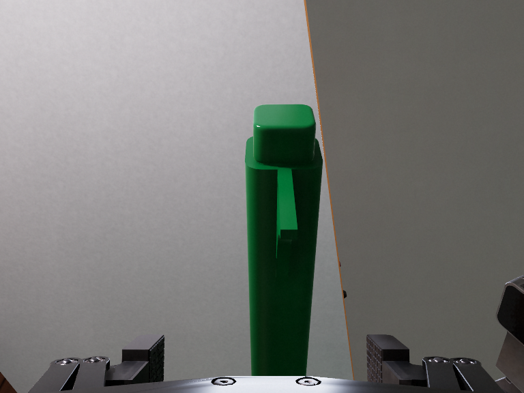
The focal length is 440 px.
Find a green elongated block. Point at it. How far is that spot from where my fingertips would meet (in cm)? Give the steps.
Where the fingertips would meet: pixel (265, 365), depth ≈ 13.4 cm
Green elongated block: pixel (272, 228), depth ≈ 13.8 cm
Ahead = object depth - fingertip depth = 13.8 - 13.4 = 0.4 cm
Right of the fingertips ≈ 0.2 cm
Down from the fingertips ≈ -4.2 cm
Straight-line distance = sqrt(ahead^2 + right^2 + down^2) = sqrt(0.4^2 + 0.2^2 + (-4.2)^2) = 4.2 cm
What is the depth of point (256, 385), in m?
0.08
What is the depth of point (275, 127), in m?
0.12
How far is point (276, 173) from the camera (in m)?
0.13
